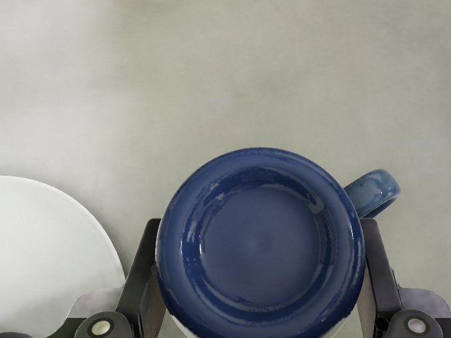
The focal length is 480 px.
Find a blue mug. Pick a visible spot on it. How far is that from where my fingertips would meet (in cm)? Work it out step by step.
Where the fingertips would meet: pixel (263, 234), depth ~ 15.8 cm
Blue mug: pixel (265, 215), depth ~ 13.1 cm
Forward = object depth - fingertip depth = 13.1 - 15.8 = -2.7 cm
Right of the fingertips ~ 0.1 cm
Down from the fingertips ~ -1.2 cm
Straight-line distance = sqrt(forward**2 + right**2 + down**2) = sqrt((-2.7)**2 + 0.1**2 + (-1.2)**2) = 3.0 cm
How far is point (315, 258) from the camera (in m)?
0.125
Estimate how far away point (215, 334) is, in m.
0.114
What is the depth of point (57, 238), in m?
0.214
